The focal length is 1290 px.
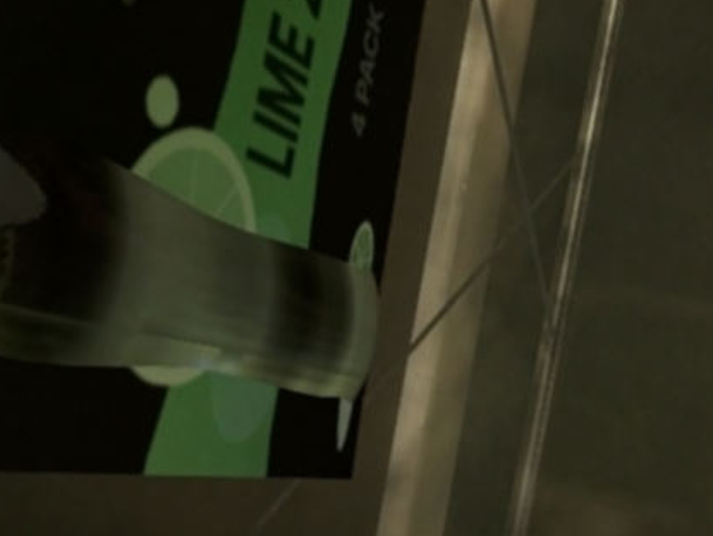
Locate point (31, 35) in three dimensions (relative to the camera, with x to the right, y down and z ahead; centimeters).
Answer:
(-3.4, -2.4, 13.8)

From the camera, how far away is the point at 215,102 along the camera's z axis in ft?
0.56

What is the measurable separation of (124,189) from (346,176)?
62 millimetres

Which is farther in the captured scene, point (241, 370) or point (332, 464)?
point (332, 464)

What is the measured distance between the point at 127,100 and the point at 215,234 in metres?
0.03

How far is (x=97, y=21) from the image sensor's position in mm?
148

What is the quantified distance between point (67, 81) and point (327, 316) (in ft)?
0.23

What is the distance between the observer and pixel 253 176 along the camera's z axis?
0.18 metres

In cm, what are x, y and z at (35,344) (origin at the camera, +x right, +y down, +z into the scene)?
(-3.5, 0.8, 14.4)

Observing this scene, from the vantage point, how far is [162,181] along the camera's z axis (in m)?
0.16

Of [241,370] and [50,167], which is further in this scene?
[241,370]

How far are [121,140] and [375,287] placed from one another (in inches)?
3.00

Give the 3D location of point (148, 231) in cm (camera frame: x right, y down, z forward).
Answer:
(-2.5, -0.4, 15.8)

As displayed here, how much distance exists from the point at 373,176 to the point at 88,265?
82 mm

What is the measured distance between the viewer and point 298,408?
0.20m

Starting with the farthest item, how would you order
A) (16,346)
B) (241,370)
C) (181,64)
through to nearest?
(241,370) > (181,64) > (16,346)

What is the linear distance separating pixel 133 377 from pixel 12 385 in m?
0.02

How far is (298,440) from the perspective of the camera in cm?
20.4

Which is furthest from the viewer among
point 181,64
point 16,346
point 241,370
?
point 241,370

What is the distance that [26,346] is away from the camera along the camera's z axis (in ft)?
0.47

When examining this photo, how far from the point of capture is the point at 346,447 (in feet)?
0.72

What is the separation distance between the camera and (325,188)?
204 mm

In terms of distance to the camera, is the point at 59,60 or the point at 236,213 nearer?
the point at 59,60
